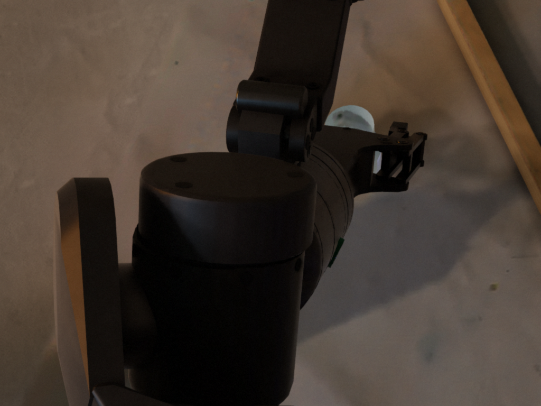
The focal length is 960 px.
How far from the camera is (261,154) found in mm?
359

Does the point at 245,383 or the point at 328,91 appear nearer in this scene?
the point at 245,383

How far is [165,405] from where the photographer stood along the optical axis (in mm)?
257

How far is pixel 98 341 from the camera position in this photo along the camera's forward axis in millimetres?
264

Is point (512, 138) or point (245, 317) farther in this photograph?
point (512, 138)

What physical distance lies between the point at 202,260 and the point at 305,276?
0.068m

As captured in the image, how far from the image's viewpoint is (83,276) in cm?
27.0

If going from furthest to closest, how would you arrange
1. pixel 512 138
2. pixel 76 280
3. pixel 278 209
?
pixel 512 138, pixel 278 209, pixel 76 280

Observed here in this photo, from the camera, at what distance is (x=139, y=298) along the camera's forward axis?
30.4 centimetres

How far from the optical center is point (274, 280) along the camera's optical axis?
0.300 metres

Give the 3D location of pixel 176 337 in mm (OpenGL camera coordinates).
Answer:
(-29, -42, -300)

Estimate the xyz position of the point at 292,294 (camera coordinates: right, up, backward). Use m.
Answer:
(0.007, -0.029, -0.309)

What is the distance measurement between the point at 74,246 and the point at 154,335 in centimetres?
4.6

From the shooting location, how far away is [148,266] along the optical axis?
0.988 feet

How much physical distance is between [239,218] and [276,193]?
0.048ft

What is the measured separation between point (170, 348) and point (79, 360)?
0.143 feet

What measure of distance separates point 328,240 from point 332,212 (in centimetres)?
1.7

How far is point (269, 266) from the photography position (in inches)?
11.68

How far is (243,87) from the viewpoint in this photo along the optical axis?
35.6 centimetres

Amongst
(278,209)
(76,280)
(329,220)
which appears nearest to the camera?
(76,280)

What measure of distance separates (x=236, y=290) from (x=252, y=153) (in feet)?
0.262

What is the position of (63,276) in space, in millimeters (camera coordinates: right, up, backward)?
(-59, -21, -275)

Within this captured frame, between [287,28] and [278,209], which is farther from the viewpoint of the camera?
[287,28]
